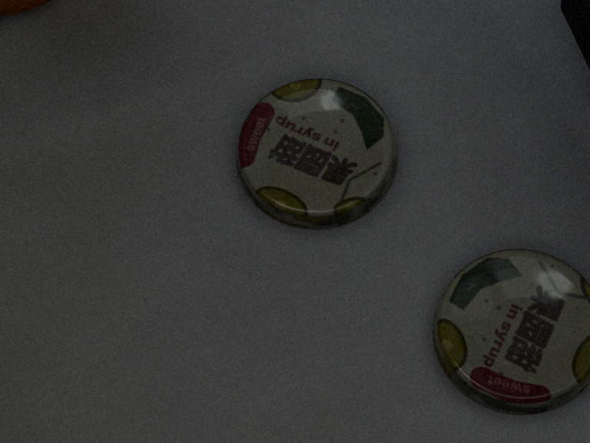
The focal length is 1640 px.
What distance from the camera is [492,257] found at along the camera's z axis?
56.0 cm

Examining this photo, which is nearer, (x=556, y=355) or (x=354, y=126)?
(x=556, y=355)

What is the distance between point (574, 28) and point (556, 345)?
10.6 centimetres

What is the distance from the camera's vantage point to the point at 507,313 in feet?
1.82

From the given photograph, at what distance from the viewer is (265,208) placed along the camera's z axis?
579 mm

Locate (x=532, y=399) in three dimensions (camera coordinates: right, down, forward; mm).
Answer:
(78, 58, 537)

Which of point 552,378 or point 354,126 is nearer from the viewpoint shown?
point 552,378

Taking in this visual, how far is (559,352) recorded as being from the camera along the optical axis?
21.49 inches

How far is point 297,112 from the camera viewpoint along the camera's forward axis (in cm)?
59.1

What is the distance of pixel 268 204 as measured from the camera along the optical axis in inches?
22.63

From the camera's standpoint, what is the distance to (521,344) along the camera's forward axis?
1.800ft

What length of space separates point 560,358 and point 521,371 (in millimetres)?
14

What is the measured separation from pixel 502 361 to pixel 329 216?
0.08m

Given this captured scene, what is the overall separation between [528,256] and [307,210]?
7.8cm

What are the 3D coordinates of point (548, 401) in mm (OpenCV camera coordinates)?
(83, 59, 538)

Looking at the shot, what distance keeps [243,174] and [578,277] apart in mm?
122

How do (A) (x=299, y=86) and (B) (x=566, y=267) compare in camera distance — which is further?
(A) (x=299, y=86)

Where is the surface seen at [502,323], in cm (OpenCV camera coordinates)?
(7.0, 3.4, 55.2)

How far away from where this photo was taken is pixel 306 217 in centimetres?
57.2

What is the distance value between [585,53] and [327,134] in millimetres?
99

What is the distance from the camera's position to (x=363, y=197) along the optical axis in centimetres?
57.3
